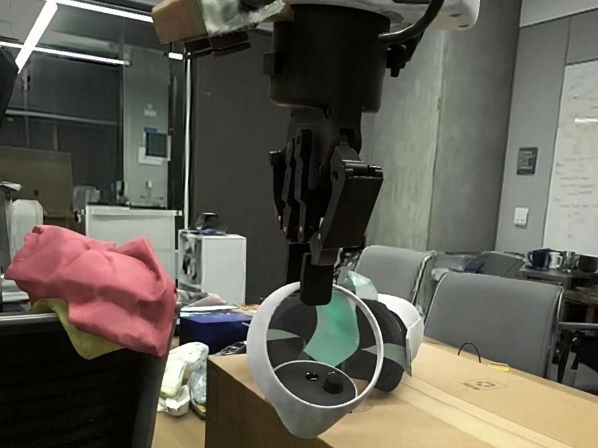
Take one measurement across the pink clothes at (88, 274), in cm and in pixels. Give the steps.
Real span ≈ 17.2 cm
Endpoints: (20, 249), (174, 306)
Apparent span = √((174 - 20)² + (306 - 249)²) = 164 px
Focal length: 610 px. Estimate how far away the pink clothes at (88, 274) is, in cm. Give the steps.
Depth = focal length × real span / apparent span = 610 × 17.2 / 164 = 64.0 cm
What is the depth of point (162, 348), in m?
0.710
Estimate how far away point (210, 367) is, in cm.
79.6
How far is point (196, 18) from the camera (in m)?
0.301
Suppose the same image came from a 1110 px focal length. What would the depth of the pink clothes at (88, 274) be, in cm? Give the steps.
Depth = focal length × real span / apparent span = 1110 × 17.2 / 164 = 116.4 cm
